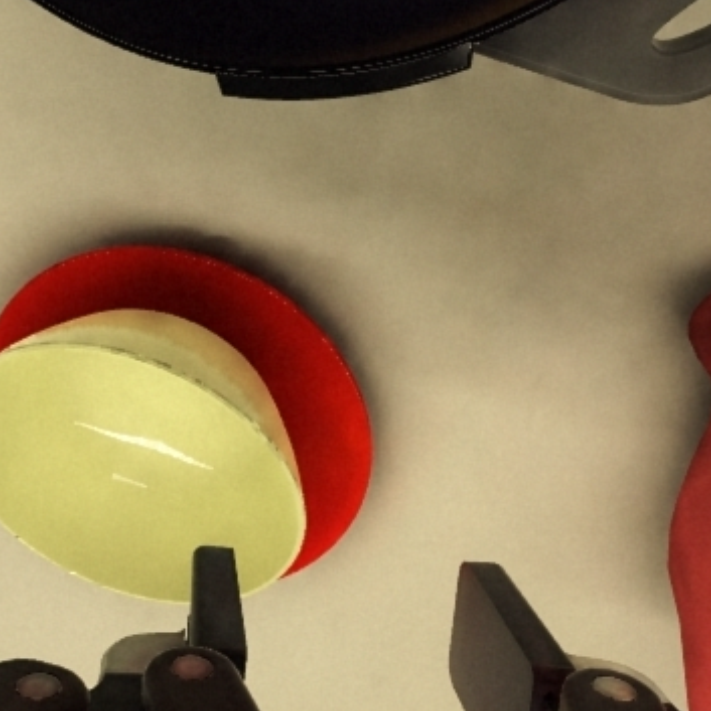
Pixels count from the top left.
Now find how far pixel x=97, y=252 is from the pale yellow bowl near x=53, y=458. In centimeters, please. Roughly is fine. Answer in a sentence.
The estimated distance from pixel x=97, y=252 to the pale yellow bowl near x=53, y=458 is 6 cm.
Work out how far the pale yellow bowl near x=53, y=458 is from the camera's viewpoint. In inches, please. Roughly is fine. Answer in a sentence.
Measured from the camera, the pale yellow bowl near x=53, y=458 is 9 in away.
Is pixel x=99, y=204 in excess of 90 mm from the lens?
yep
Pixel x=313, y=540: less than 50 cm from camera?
yep
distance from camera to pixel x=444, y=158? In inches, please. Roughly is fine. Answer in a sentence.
The distance between the lens and pixel x=444, y=158 is 8 in.
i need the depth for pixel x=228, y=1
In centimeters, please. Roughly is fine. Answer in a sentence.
Pixel x=228, y=1 sits 14 cm from the camera.
